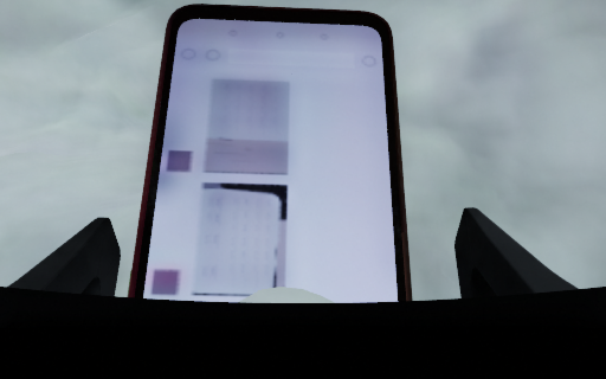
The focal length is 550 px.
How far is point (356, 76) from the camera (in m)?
0.182
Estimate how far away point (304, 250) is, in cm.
15.6
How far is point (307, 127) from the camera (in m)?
0.173
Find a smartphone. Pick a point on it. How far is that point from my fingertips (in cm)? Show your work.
Where the fingertips would meet: pixel (286, 229), depth: about 14.0 cm
Smartphone: pixel (260, 108), depth: about 17.5 cm
Ahead = object depth - fingertip depth = 17.5 - 14.0 = 3.5 cm
Right of the fingertips: about -0.9 cm
Down from the fingertips: about -3.6 cm
Straight-line distance = sqrt(ahead^2 + right^2 + down^2) = sqrt(3.5^2 + (-0.9)^2 + (-3.6)^2) = 5.1 cm
